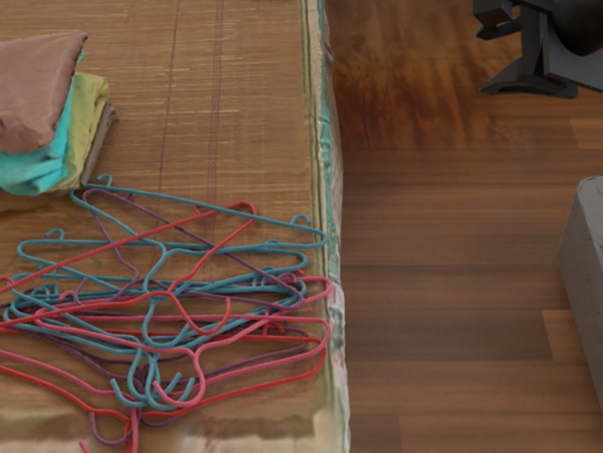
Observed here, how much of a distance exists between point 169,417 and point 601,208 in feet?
3.354

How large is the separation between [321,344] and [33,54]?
66.1cm

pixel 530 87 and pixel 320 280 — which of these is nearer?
pixel 530 87

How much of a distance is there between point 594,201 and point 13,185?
42.73 inches

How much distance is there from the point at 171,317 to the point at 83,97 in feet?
1.431

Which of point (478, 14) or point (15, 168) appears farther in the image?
point (15, 168)

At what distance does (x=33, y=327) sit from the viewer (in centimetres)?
125.5

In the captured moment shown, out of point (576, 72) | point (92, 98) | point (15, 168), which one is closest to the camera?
point (576, 72)

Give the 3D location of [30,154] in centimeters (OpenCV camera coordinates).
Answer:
(-40.2, -10.6, 139.4)

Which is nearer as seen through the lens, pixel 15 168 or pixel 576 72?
pixel 576 72

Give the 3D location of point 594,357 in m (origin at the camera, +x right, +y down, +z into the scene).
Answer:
(0.541, 0.243, 1.765)

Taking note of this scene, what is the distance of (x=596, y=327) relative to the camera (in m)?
1.749

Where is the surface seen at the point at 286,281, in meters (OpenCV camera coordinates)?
(-0.021, 0.077, 1.333)

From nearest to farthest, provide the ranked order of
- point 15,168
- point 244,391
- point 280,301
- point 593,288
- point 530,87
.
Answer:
1. point 530,87
2. point 244,391
3. point 280,301
4. point 15,168
5. point 593,288

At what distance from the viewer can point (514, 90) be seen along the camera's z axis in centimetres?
82.2

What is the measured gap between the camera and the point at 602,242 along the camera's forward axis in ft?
5.784

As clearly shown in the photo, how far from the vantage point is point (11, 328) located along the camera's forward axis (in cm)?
126.4

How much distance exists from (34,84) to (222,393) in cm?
57.6

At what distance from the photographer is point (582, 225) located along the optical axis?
71.97 inches

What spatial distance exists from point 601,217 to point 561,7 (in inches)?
44.93

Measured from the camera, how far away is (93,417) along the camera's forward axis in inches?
45.74

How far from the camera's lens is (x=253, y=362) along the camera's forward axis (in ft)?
4.040

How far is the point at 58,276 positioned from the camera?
131.4 cm
